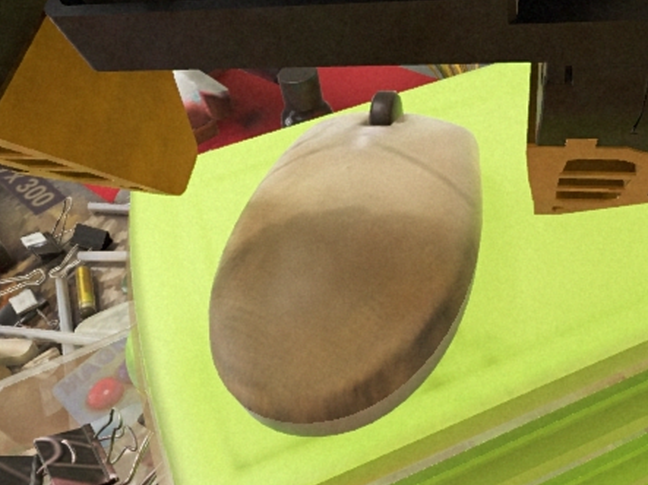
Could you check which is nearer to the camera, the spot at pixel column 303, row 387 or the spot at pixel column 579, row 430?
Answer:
the spot at pixel column 303, row 387
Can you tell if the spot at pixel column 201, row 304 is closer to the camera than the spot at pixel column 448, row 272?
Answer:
no
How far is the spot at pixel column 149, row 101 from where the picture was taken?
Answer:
14.7 centimeters
